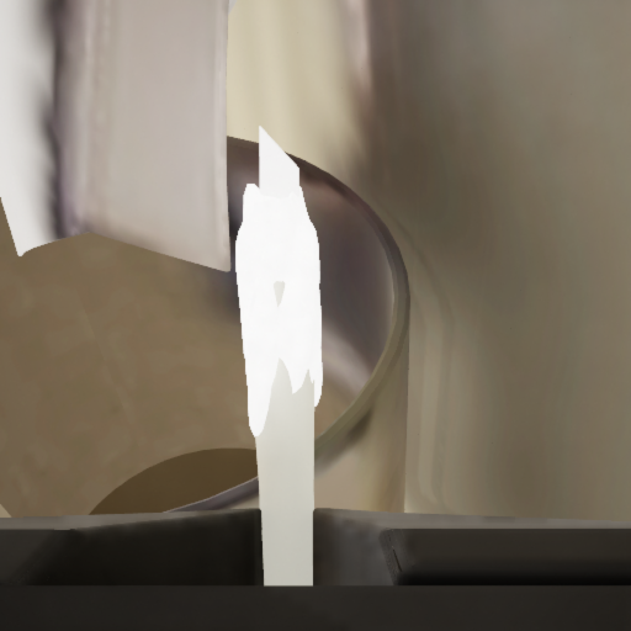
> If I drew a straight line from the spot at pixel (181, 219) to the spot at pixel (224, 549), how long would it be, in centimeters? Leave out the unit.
6.0
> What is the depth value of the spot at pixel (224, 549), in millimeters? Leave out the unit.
69
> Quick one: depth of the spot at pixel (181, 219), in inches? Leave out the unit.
4.5
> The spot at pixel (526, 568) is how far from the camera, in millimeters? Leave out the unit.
29
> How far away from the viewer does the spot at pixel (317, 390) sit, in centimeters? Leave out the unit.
9.4
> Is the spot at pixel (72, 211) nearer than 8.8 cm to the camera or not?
No
